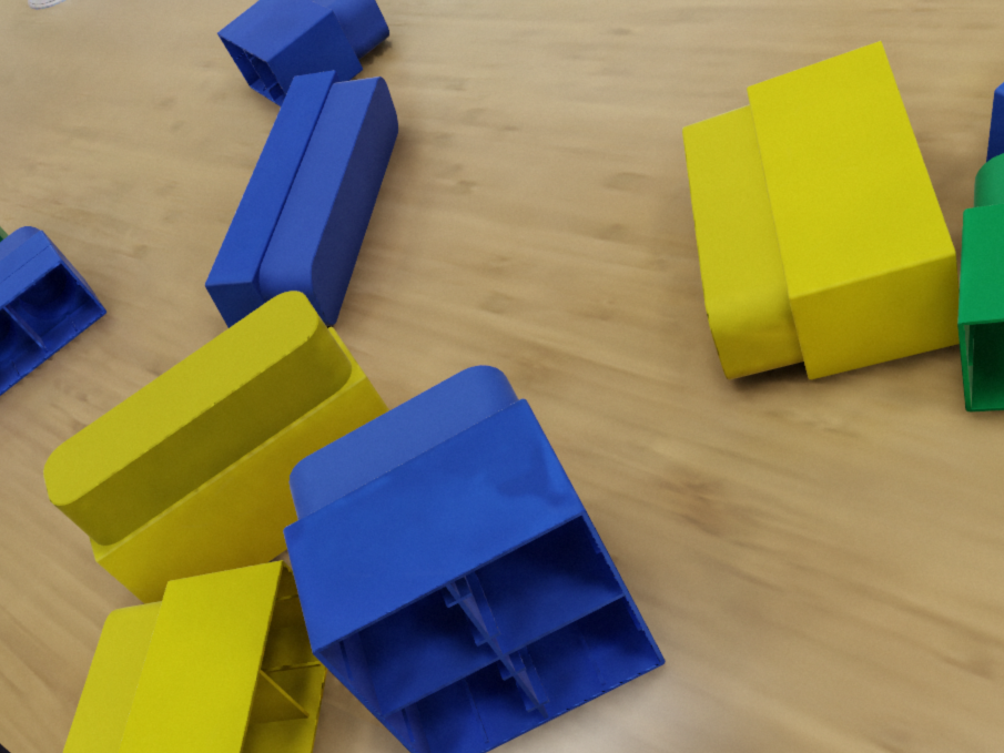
1. Before I pick it up, is the large blue block at <486, 538> wider than 10 centimetres?
no
2. Estimate how far from the lens the yellow block at <817, 206> is. Measure in centimeters. Round it. Tell me briefly.
The yellow block at <817, 206> lies at roughly 28 centimetres from the camera.
